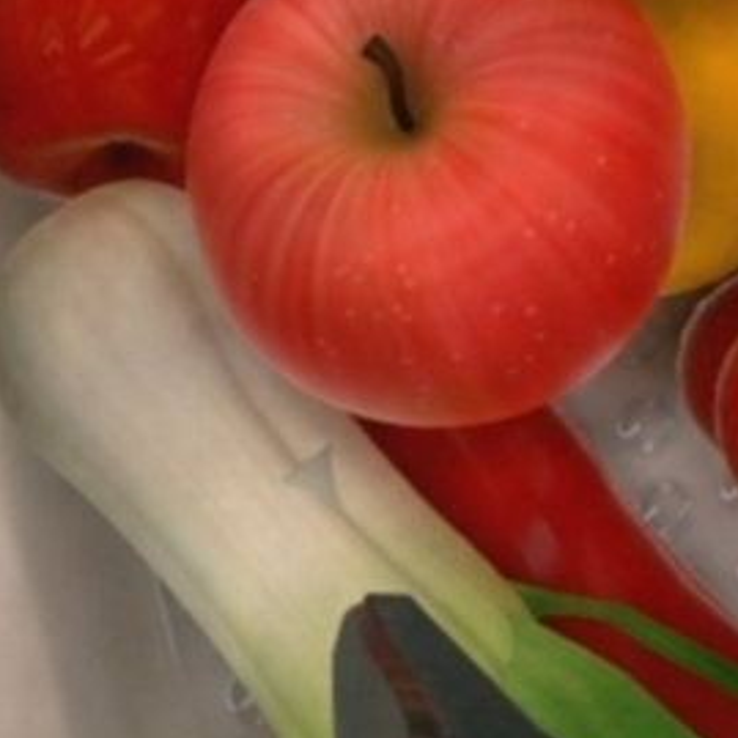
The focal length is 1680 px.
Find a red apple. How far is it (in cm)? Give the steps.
Location: (448, 124)
Endpoints: (186, 170), (688, 170)
Size in the image = 688 - 186 = 502 px
True size ≈ 7.3 cm
Depth = focal length · true size / size in the image = 1680 · 7.3 / 502 = 24.4 cm
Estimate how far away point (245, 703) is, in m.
0.345
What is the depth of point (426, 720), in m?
0.110
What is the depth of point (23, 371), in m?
0.285
